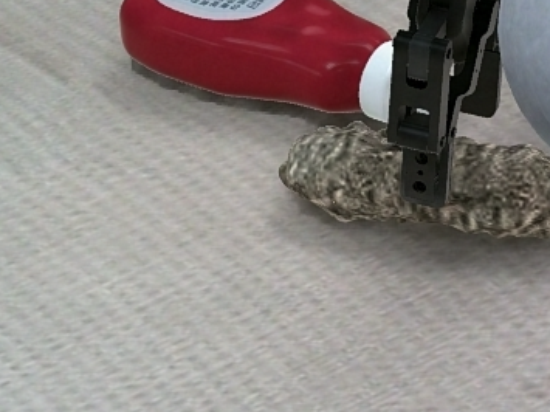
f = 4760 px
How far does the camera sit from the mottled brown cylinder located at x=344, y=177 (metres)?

Roughly 2.2 m.

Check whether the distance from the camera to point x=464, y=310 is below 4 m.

Yep.

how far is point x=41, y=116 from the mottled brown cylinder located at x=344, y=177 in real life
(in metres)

Roughly 0.2 m.

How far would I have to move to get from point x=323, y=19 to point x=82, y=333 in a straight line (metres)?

Roughly 0.2 m.

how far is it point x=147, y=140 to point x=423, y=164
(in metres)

Roughly 0.2 m.

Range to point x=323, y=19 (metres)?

Roughly 2.3 m.

